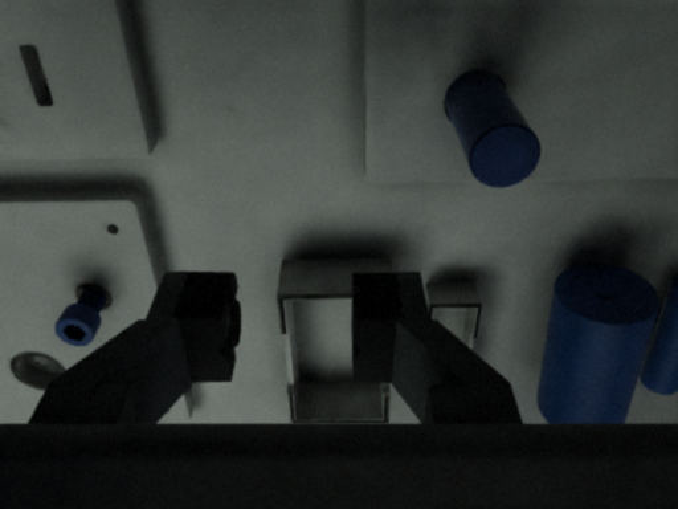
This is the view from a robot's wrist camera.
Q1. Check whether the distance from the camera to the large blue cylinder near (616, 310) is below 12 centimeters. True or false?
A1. False

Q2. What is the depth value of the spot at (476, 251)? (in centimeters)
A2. The camera sees the spot at (476, 251) at a depth of 20.6 centimeters.

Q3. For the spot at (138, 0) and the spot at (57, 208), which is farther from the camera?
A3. In terms of distance to the camera, between the spot at (138, 0) and the spot at (57, 208) the larger belongs to the spot at (57, 208).

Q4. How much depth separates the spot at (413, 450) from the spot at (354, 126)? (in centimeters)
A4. How much farther the spot at (354, 126) is than the spot at (413, 450) from the camera: 10.4 centimeters.

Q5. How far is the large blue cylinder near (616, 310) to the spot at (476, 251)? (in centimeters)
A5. The large blue cylinder near (616, 310) and the spot at (476, 251) sit about 4.9 centimeters from each other.

